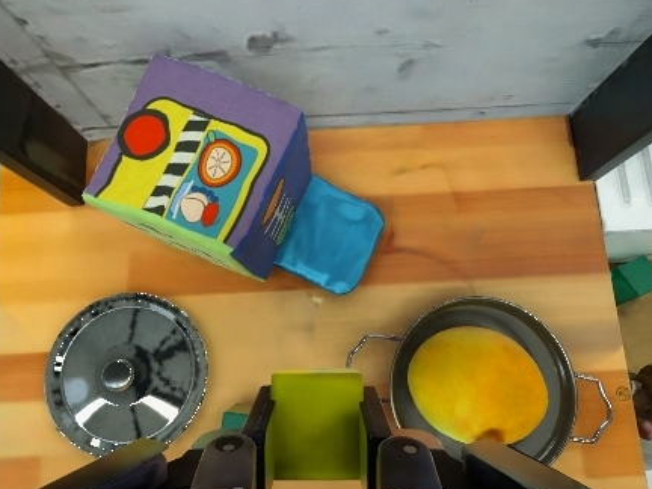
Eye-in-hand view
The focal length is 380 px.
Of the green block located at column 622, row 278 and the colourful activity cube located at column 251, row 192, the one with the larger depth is the green block.
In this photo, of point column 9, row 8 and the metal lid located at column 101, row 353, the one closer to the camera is point column 9, row 8.
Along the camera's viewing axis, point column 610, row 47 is 21.4 cm out.
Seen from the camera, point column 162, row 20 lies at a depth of 18.1 cm.
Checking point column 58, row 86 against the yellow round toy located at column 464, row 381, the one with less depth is the yellow round toy located at column 464, row 381.
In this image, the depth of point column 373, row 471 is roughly 8.9 cm.
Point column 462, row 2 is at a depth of 18.3 cm.
